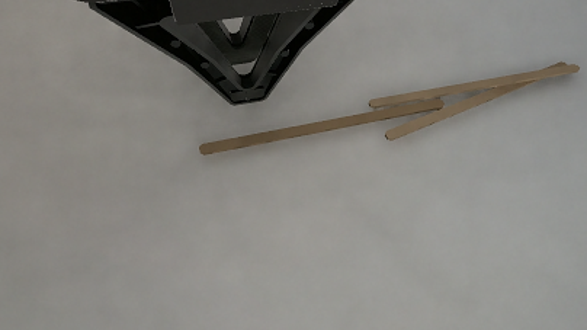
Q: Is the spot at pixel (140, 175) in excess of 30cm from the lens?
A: no
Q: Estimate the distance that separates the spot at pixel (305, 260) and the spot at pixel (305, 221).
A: about 1.5cm
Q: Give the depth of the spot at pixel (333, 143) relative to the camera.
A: about 19.4cm
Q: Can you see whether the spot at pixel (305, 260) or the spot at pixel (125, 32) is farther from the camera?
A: the spot at pixel (125, 32)
